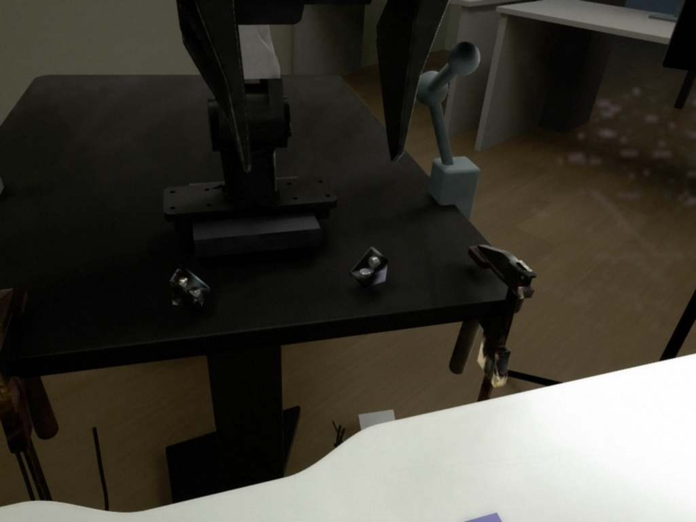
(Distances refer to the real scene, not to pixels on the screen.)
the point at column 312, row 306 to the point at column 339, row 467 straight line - 0.178 m
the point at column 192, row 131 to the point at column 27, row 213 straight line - 0.341 m
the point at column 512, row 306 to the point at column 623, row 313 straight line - 1.471 m
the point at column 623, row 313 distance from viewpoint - 1.827 m
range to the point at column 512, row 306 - 0.575 m
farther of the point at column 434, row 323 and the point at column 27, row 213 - the point at column 27, row 213
